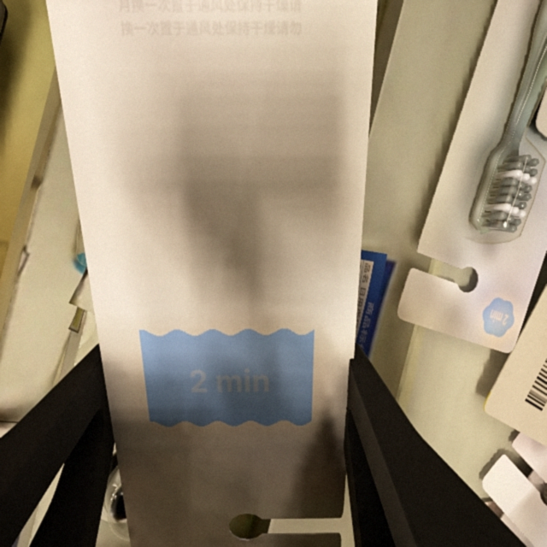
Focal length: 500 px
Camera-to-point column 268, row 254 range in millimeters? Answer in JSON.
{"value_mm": 101}

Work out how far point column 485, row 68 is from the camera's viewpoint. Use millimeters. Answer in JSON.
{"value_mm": 174}

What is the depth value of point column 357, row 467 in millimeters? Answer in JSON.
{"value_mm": 109}

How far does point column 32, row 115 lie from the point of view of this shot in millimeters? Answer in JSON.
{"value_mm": 1167}

